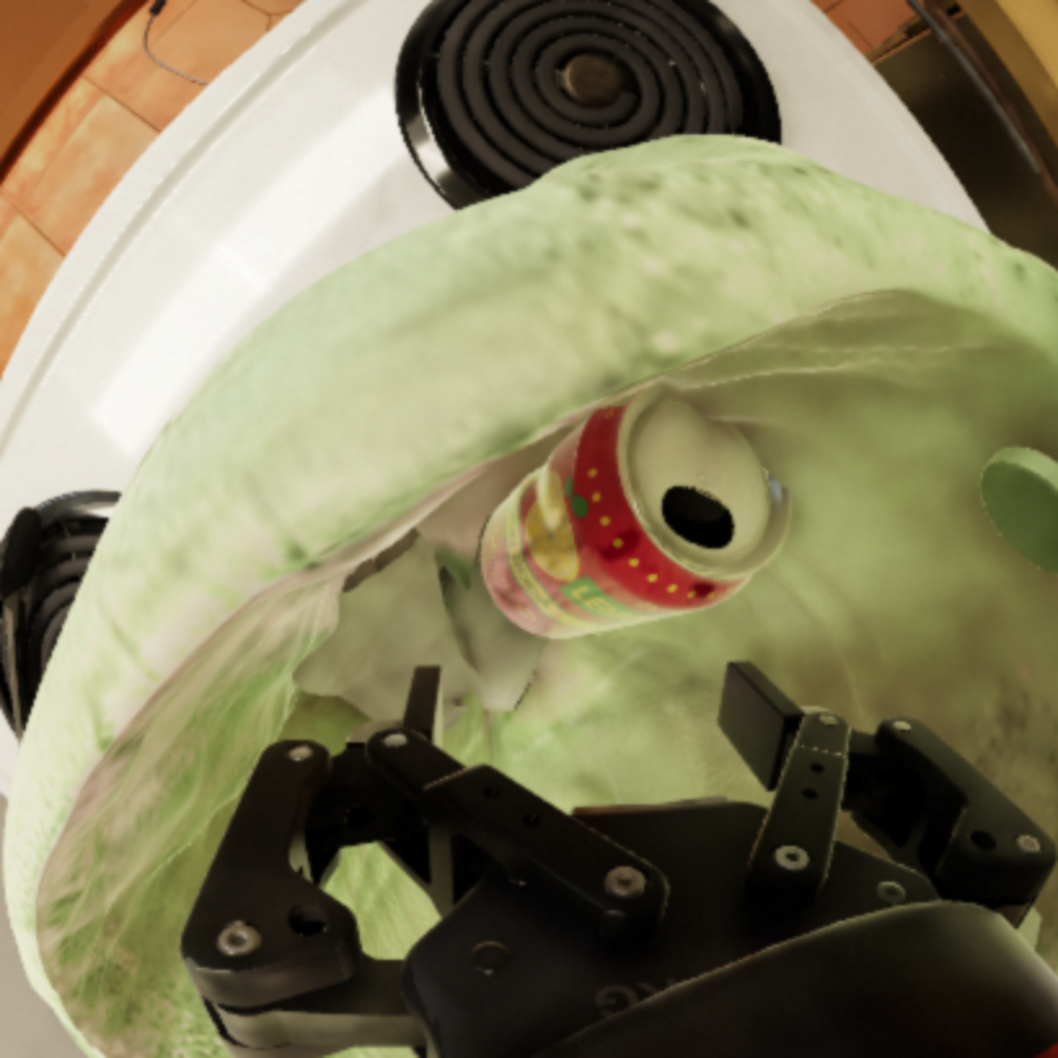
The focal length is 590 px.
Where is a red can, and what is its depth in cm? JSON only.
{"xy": [637, 523], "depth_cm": 13.5}
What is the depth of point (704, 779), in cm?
19.7
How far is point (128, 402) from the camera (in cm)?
25.3
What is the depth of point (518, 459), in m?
0.25
